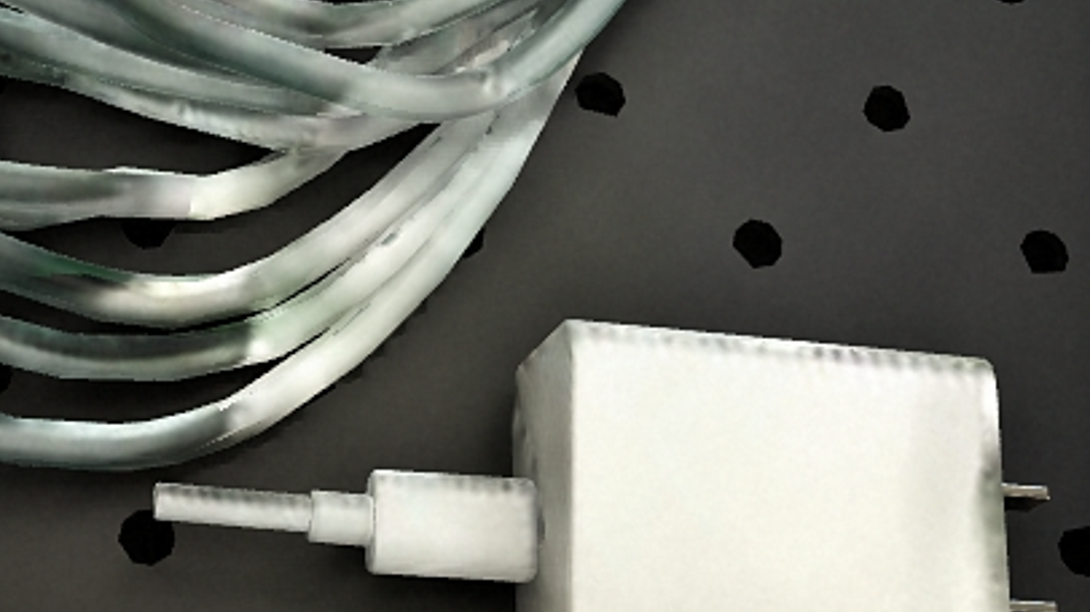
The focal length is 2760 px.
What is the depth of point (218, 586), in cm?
29.4
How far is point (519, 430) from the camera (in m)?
0.303
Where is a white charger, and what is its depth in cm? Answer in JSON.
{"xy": [817, 463], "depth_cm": 28.8}
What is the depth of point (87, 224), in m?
0.308
